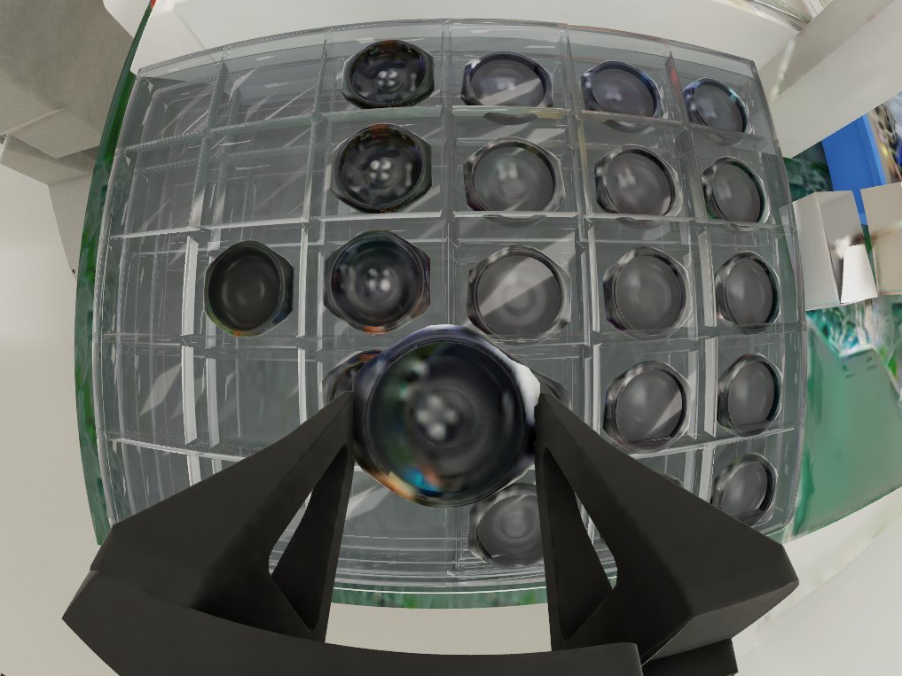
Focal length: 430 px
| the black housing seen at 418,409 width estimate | 5 centimetres |
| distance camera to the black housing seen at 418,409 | 11 centimetres |
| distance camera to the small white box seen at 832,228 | 30 centimetres |
